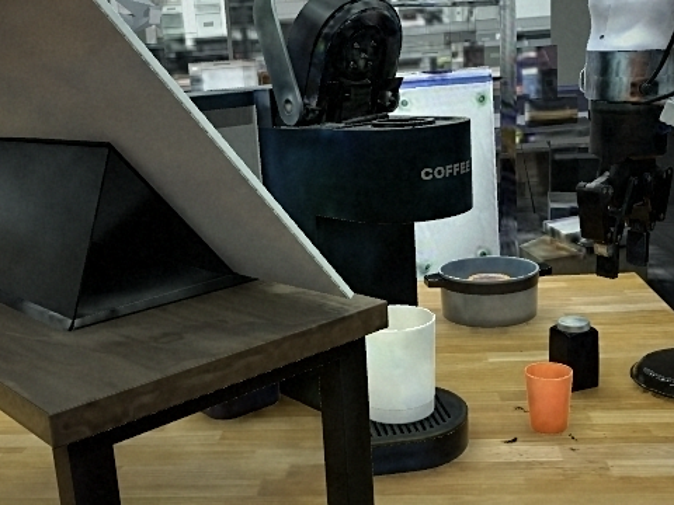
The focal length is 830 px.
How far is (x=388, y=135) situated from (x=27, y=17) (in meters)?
0.342

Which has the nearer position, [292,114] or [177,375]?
[177,375]

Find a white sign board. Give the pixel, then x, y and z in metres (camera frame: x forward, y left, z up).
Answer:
(125, 227), at (0.565, 0.144, 0.017)

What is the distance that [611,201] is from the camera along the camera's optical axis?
2.762ft

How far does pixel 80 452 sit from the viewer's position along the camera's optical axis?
360 mm

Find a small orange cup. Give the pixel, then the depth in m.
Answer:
[545, 408], 0.721 m

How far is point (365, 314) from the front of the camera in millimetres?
456

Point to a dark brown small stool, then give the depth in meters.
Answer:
[157, 355], 0.401 meters

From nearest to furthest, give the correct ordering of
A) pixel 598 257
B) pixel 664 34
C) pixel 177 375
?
pixel 177 375 → pixel 664 34 → pixel 598 257

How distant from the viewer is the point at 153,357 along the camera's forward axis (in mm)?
400

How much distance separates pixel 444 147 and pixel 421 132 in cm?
2.5

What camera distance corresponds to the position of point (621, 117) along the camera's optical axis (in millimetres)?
807

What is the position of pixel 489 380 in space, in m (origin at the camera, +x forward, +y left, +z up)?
(0.856, -0.156, -0.131)

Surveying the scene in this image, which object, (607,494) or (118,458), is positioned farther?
(118,458)

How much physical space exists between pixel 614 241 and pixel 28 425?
25.07 inches

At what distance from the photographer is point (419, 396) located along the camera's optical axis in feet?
2.282

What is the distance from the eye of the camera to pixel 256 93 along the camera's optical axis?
0.779m

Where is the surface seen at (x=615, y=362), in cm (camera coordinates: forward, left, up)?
(88.3, -29.3, -11.6)

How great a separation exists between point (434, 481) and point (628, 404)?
9.05 inches

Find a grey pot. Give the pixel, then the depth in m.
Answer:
(466, 296), 1.014 m

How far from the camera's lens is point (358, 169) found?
0.685 meters
